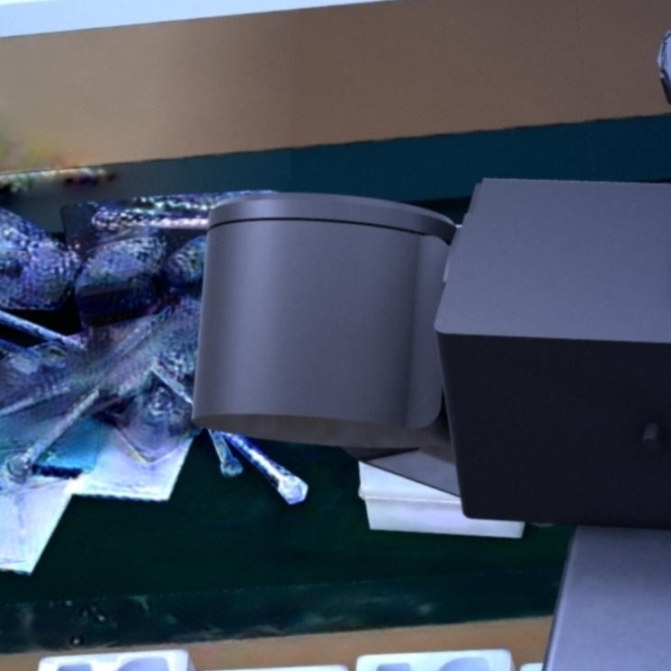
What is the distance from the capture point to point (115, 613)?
2.145 m

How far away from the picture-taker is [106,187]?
2.503m

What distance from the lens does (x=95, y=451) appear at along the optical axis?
227.4 cm

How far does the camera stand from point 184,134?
253.8 cm

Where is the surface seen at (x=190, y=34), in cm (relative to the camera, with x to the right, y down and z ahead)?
(-12.3, -25.5, 264.2)

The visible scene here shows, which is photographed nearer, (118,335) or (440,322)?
(440,322)

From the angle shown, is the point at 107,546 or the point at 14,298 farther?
the point at 14,298

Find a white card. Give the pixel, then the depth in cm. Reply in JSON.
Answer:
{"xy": [145, 478], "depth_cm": 225.3}

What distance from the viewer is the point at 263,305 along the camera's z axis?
1.425m

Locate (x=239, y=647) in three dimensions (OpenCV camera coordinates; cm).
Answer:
(-6.4, 21.0, 210.3)

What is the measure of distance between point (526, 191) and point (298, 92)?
1132mm

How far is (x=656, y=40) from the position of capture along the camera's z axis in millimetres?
2548

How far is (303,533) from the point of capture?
7.194 feet

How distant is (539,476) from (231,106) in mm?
1176

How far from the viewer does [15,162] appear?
2.541 m

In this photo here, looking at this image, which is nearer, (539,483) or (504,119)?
(539,483)

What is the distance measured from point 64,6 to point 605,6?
3.051 feet

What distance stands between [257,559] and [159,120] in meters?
0.512
